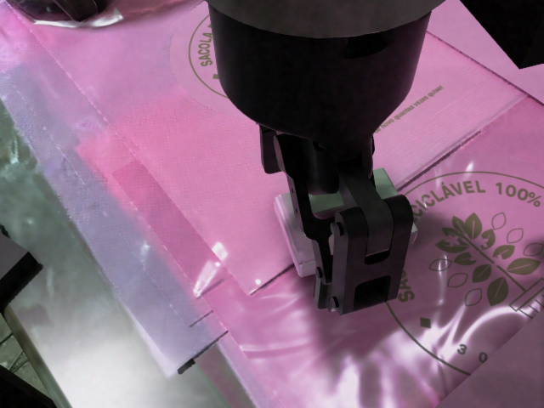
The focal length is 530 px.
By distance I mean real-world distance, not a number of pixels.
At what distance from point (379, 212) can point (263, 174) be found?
0.731ft

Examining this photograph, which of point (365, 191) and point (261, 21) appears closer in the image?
point (261, 21)

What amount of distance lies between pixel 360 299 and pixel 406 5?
11.8 cm

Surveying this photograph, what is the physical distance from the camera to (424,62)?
0.46 meters

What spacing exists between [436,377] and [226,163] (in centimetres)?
20.9

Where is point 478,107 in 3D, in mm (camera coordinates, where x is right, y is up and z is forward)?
(164, 76, 422)

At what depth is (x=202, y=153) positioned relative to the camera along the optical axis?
1.356 ft

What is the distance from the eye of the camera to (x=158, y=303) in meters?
0.35

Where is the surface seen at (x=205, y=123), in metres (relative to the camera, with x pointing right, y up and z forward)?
(-0.054, 0.065, 0.431)

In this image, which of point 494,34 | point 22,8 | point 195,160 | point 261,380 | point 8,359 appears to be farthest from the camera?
point 8,359

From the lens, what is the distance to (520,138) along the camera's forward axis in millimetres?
404

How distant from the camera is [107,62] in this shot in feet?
1.58

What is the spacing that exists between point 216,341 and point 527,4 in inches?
9.80

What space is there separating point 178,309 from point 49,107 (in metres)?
0.23

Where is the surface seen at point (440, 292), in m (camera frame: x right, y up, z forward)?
(0.107, -0.056, 0.339)

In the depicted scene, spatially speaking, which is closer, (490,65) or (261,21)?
(261,21)

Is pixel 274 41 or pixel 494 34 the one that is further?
pixel 494 34

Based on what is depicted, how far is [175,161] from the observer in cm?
41.1

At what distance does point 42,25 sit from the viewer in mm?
513

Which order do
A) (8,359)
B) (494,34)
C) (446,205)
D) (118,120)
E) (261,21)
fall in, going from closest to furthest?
(261,21) < (494,34) < (446,205) < (118,120) < (8,359)

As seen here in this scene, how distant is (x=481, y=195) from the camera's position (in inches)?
14.86

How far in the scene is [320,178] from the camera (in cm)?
20.0

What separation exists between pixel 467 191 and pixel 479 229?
3.2cm
